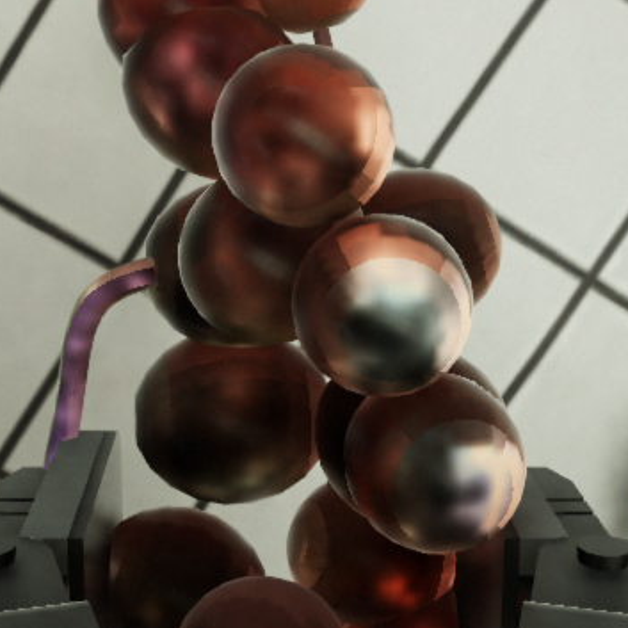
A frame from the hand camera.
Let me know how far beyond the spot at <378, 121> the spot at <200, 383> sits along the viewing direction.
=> Approx. 2.6 centimeters.
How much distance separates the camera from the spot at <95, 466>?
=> Approx. 15.2 centimeters.
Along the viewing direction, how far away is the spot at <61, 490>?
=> Approx. 14.5 centimeters.
